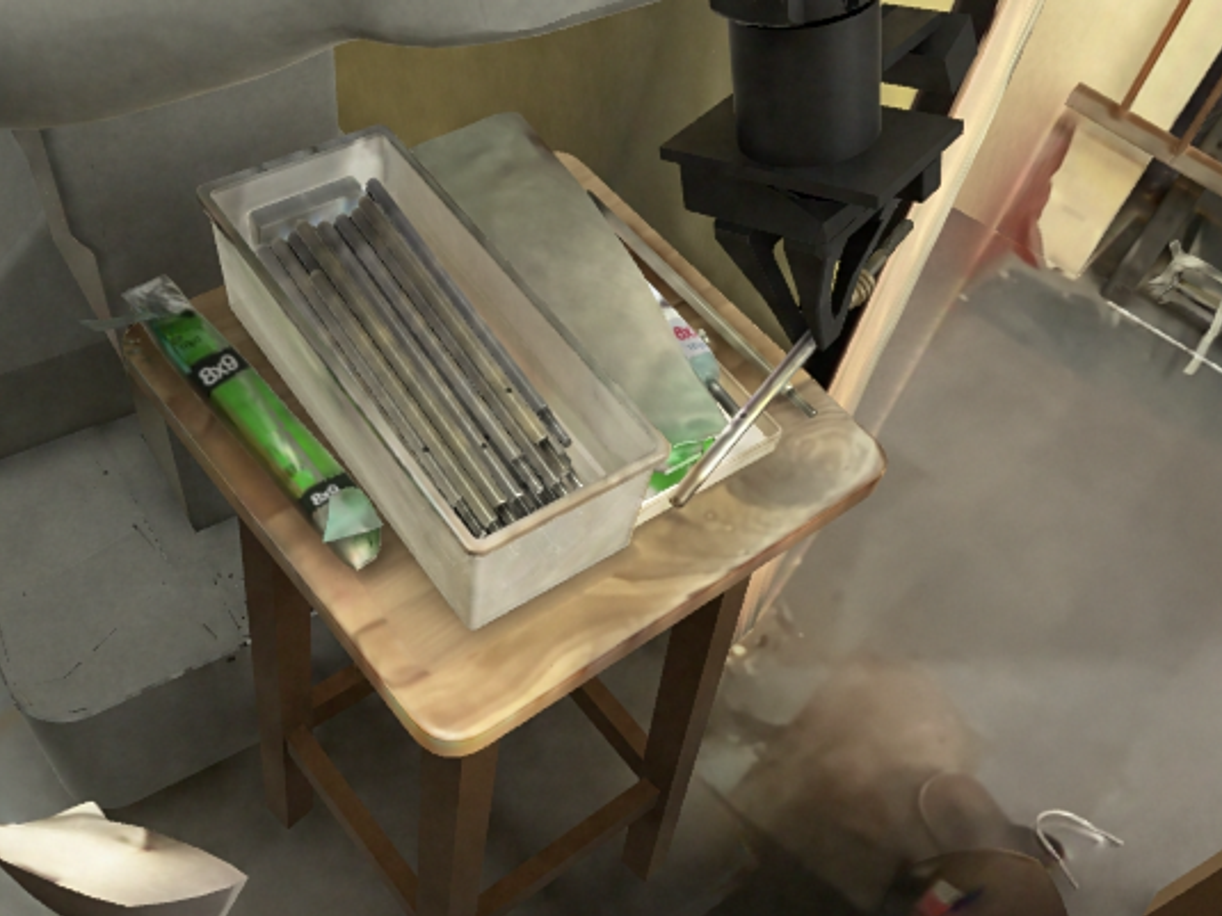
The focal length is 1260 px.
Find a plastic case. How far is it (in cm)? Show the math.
Pixel: (608, 439)
Edges: (287, 155), (590, 566)
Size in the image = √((590 - 287)² + (566 - 155)²) = 511 px
Actual size ≈ 27.3 cm
Distance from the camera = focal length · actual size / size in the image = 1260 · 27.3 / 511 = 67.3 cm
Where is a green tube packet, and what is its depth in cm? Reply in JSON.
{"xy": [320, 485], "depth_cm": 62.1}
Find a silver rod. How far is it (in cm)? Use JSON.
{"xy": [686, 485], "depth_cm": 52.8}
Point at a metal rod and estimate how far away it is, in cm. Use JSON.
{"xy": [480, 531], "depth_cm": 60.9}
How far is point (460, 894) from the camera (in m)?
0.889
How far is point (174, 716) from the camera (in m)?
1.085
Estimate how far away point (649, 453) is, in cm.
58.3
